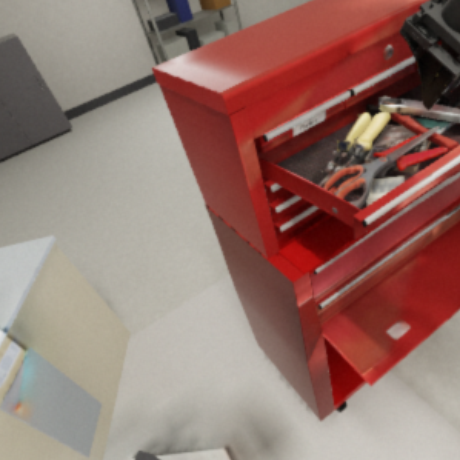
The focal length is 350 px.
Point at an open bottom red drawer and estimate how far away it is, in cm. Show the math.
Pixel: (396, 326)
Edges: (407, 260), (454, 315)
Apparent size = √((454 - 407)² + (315 - 260)²) = 72 px
True size ≈ 16.5 cm
Distance = focal length × true size / apparent size = 350 × 16.5 / 72 = 80.2 cm
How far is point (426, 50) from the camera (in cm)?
46.1
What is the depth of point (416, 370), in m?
1.192
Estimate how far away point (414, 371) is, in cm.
119.0
